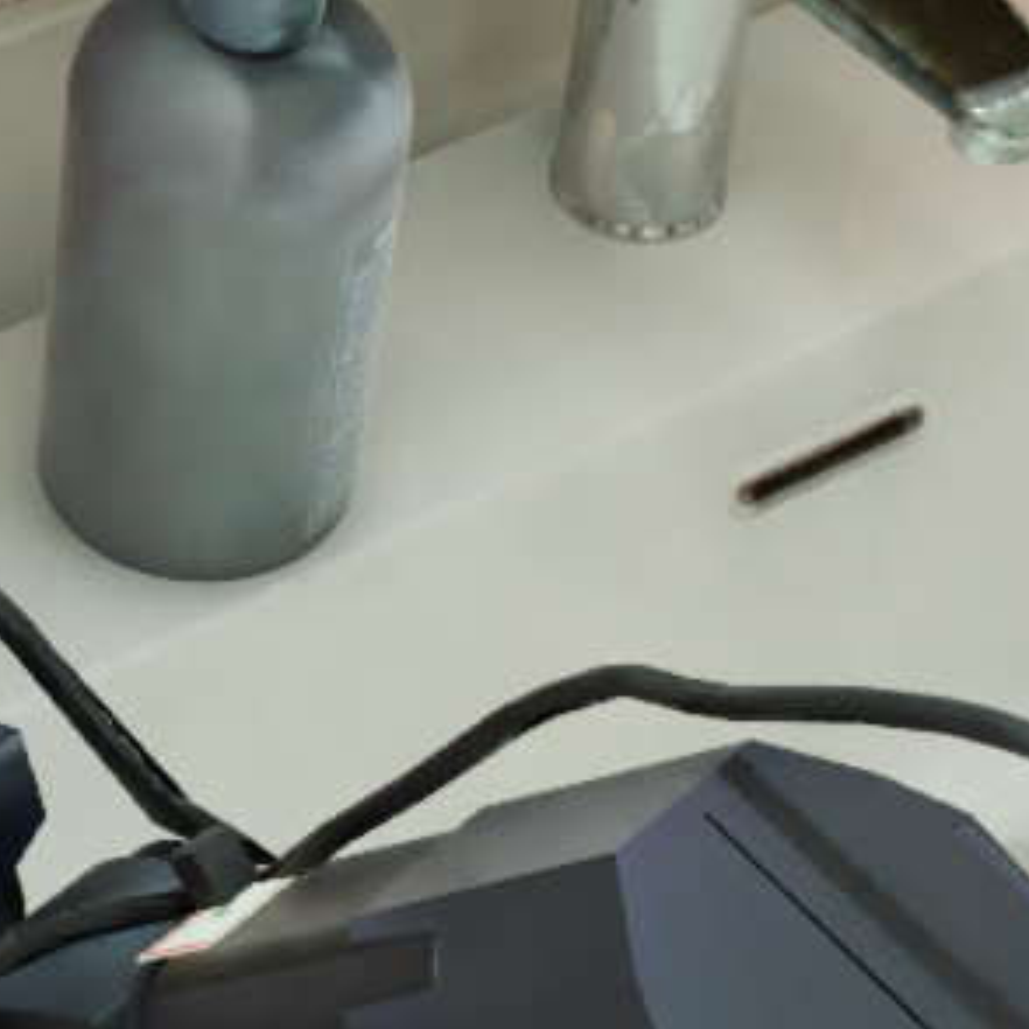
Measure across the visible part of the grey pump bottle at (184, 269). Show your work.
Physical span ≈ 7.2 cm
Edge pixels: (52, 252), (384, 297)
Span in the image = √((384 - 52)² + (297 - 252)²) = 335 px
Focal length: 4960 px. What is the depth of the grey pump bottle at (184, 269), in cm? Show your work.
Distance = focal length · physical span / span in the image = 4960 · 7.2 / 335 = 106.6 cm
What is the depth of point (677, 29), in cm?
116.0
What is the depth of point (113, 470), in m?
1.089
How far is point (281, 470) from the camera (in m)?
1.088
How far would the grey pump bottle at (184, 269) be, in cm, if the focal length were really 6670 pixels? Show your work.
Distance = focal length · physical span / span in the image = 6670 · 7.2 / 335 = 143.4 cm
